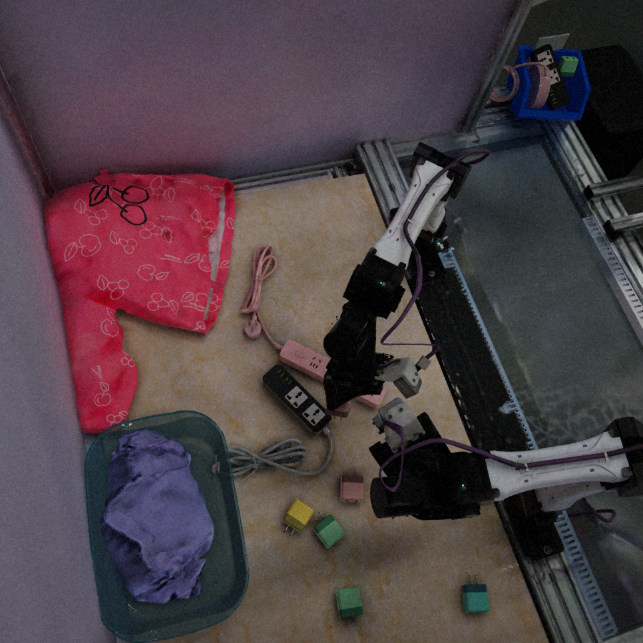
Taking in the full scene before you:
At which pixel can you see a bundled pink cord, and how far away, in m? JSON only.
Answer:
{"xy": [257, 270], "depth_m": 1.399}

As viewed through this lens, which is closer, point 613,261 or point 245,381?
point 245,381

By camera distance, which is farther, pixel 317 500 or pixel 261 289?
pixel 261 289

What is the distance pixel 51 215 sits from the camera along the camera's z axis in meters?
1.332

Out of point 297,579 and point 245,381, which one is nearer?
point 297,579

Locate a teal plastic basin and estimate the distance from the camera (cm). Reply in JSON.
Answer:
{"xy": [149, 623], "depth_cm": 109.8}

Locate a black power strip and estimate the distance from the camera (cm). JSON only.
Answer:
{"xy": [315, 420], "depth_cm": 127.3}

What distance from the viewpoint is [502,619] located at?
3.891ft

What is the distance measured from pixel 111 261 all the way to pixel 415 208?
665 mm

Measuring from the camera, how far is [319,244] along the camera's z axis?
148.1 centimetres

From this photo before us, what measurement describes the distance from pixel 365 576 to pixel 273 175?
94.6 centimetres

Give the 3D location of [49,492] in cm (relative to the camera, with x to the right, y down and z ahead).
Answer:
(-37.7, 23.7, 89.5)

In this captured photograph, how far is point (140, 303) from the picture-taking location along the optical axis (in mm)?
1316

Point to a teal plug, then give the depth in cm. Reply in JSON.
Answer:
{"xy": [476, 596], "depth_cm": 117.1}

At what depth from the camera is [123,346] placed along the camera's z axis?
1.327m

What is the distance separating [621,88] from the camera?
2.130 metres

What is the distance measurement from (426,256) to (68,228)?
771 millimetres

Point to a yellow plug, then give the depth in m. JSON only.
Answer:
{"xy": [295, 514], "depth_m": 1.198}

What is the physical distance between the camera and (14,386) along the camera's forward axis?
839 mm

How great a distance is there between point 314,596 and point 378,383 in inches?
16.42

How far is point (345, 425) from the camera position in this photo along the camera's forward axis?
1.307m

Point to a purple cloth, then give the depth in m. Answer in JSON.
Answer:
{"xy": [163, 503], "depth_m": 1.133}

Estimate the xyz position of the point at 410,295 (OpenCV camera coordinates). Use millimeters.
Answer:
(200, -58, 1450)
